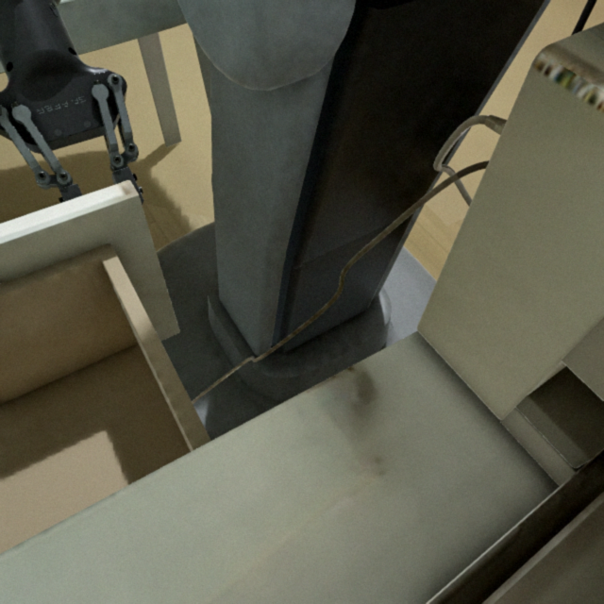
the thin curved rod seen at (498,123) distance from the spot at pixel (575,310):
12 cm.
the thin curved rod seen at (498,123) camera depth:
23 cm.
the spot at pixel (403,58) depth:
30 cm.
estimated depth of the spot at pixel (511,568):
15 cm.
